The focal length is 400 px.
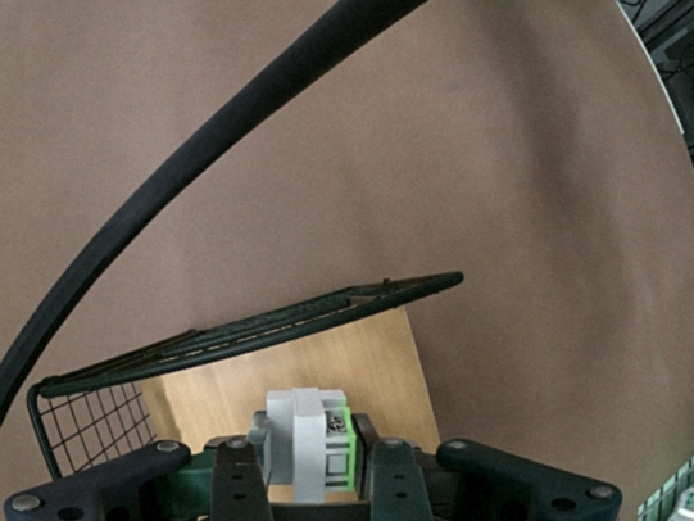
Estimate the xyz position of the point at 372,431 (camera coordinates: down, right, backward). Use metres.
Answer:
(0.059, 0.010, -0.129)

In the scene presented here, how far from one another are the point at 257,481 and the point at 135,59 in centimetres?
45.0

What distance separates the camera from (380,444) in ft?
0.36

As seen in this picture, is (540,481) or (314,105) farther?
(314,105)

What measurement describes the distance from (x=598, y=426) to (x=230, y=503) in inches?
20.01

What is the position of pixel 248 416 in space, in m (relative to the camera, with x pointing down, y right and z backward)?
(0.084, -0.051, -0.198)

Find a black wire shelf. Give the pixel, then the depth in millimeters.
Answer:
(186, 383), 195 millimeters

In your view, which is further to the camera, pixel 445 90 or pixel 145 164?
pixel 445 90

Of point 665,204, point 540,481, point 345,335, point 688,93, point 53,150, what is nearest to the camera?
point 540,481

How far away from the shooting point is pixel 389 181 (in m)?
0.39

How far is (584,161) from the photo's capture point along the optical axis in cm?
42.9

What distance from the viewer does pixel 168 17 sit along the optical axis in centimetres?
37.1

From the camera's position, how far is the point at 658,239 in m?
0.44

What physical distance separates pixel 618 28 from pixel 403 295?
0.68 m

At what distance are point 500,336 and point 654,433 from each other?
33.6cm

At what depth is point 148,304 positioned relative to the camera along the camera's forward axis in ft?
1.14

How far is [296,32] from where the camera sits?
390 millimetres

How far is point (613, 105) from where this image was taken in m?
0.45
